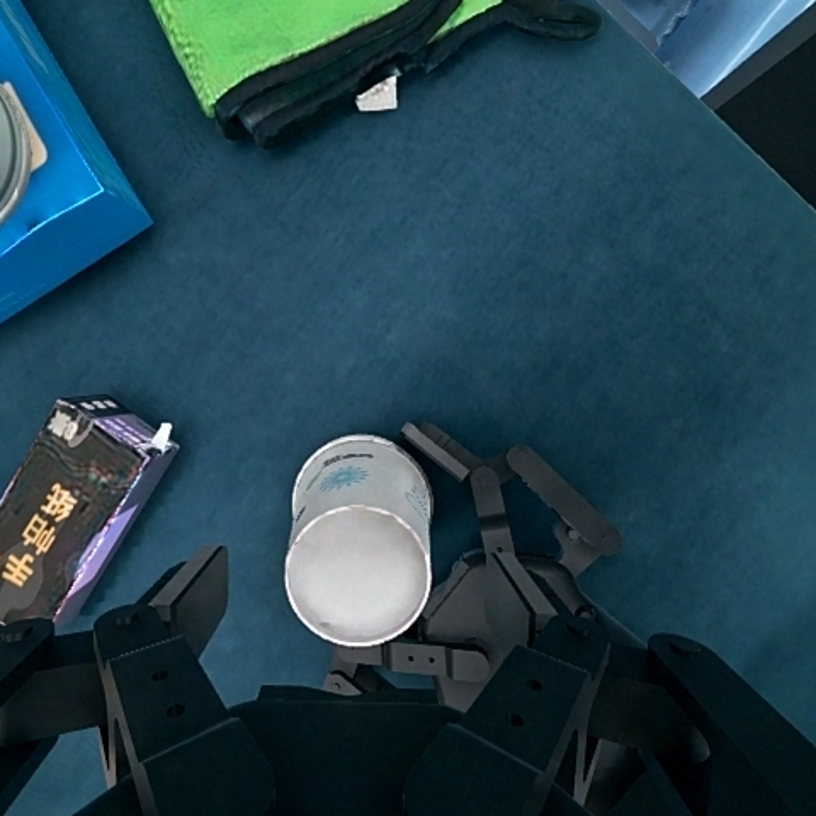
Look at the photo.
<question>Are the gripper and the paper cup seen at 345,548 aligned to within 2 centimetres?</question>
<answer>yep</answer>
<question>In image space from the wrist cam, does the gripper go up or down toward the surface at 393,529?</question>
<answer>up</answer>
<question>Can you tell me the distance from the gripper's fingers to the small black box seen at 80,461 in centimetres? No need to be exact. Don't use digits.</question>
<answer>fourteen centimetres</answer>
<question>How far is the surface at 767,252 beyond where the jaws currently end, along the gripper axis in centimetres? No need to be exact. Don't use digits.</question>
<answer>ten centimetres</answer>
<question>If the hand keeps moving straight where it points, how far until the fingertips are level with the surface at 641,510 in centimetres? No need to be exact. Don't use digits.</question>
<answer>ten centimetres</answer>
<question>What lateral and vertical jog brings the TCP onto the line toward the surface at 767,252 in centimetres? No need to be exact. Don't use digits.</question>
<answer>twenty-one centimetres to the right, then twelve centimetres up</answer>
